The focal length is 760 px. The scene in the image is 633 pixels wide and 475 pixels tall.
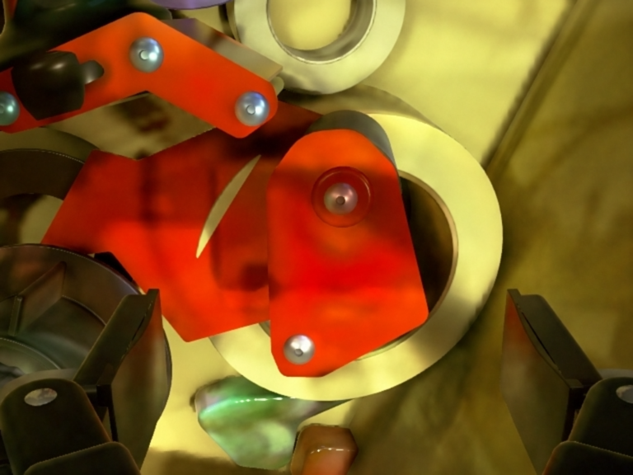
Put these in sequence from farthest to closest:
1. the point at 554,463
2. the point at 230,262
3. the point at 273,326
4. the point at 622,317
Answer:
the point at 230,262 > the point at 622,317 > the point at 273,326 > the point at 554,463

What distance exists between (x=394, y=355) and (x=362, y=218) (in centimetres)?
11.7

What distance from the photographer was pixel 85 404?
100 millimetres

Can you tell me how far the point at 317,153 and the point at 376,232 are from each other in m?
0.025

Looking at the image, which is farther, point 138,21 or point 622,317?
point 622,317

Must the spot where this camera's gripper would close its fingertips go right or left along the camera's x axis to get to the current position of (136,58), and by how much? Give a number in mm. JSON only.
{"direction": "left", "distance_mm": 46}

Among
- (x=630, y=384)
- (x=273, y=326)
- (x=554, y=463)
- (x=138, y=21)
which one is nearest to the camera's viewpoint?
(x=554, y=463)

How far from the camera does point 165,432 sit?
0.340 meters

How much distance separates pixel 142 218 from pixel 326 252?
0.084 metres

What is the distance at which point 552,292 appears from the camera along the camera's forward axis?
265 mm

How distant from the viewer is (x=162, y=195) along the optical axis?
0.251 m

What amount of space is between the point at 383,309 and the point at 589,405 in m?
0.101

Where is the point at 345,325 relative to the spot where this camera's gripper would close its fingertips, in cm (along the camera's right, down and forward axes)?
(0.5, 0.5, 4.6)

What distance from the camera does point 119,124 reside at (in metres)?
0.275

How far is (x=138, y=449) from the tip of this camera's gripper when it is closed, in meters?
0.047

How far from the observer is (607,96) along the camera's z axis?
0.880ft

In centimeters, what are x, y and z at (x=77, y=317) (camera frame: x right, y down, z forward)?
(-7.8, 2.6, 24.7)

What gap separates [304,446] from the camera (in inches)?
13.71

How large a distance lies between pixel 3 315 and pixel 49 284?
1.6cm

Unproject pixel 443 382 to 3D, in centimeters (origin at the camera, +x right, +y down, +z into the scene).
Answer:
(5.2, 5.9, 30.6)

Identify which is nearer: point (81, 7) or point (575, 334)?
point (81, 7)

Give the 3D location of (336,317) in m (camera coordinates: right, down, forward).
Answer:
(0.005, 0.021, 0.200)

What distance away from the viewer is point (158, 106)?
0.276 metres

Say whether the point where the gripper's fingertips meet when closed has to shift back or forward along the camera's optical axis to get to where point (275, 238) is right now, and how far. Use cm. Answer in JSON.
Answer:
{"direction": "forward", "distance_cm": 4.0}

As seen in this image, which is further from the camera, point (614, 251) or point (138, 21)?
point (614, 251)

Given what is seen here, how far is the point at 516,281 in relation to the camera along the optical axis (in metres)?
0.284
